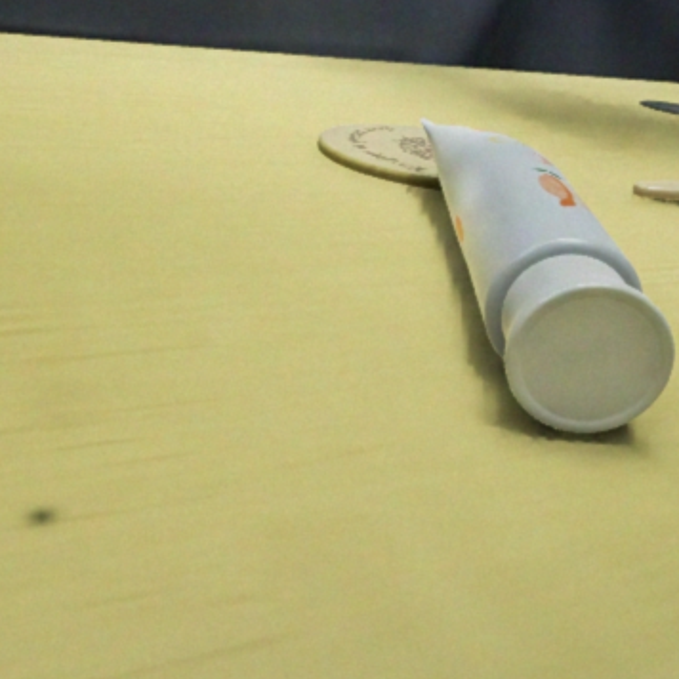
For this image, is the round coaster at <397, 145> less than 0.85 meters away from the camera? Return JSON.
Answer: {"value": true}
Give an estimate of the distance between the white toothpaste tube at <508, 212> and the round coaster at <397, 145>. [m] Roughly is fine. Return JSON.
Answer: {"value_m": 0.17}
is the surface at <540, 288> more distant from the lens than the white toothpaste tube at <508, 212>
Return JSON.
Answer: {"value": false}
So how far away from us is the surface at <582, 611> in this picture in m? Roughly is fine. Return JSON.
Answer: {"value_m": 0.12}
